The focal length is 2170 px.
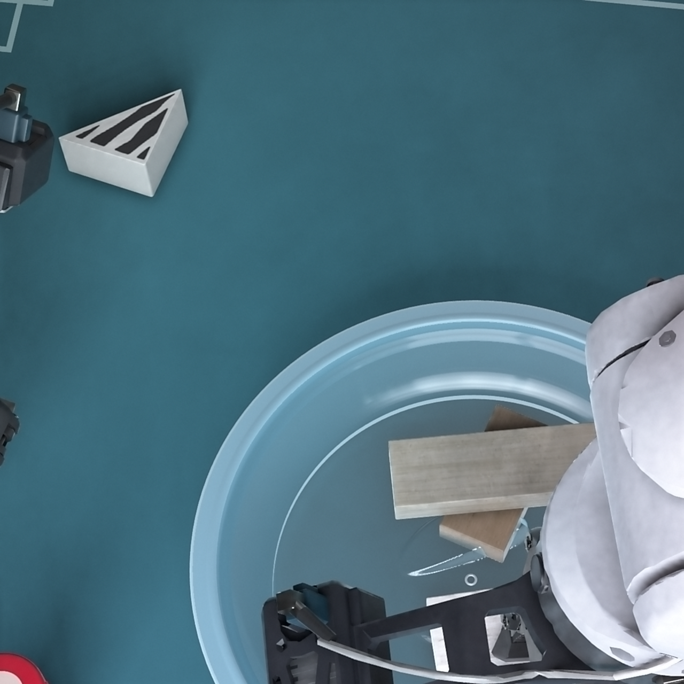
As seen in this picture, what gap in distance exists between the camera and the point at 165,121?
97.3cm

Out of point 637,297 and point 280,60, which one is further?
point 280,60

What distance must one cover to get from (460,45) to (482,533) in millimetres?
253

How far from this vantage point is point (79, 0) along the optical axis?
3.413 ft

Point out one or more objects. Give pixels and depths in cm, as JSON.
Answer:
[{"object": "white striped triangle block", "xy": [141, 139], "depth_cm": 97.0}, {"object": "brown wooden block", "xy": [488, 535], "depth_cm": 89.5}]

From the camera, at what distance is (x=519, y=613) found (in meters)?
0.720

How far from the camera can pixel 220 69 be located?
1021mm

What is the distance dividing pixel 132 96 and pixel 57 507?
20.6 cm

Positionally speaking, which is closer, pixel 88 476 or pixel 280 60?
pixel 88 476

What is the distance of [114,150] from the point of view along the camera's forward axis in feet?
3.175

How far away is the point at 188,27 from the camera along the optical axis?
3.384 ft

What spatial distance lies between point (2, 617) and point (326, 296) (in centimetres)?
20.0

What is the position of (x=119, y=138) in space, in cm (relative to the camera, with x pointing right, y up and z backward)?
(-9.9, 9.1, -97.0)

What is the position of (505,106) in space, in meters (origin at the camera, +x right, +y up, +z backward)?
(0.076, 0.109, -1.007)

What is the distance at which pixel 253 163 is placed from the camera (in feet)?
3.277

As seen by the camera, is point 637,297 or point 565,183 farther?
point 565,183

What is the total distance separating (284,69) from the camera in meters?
1.020

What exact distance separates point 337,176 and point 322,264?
46 mm
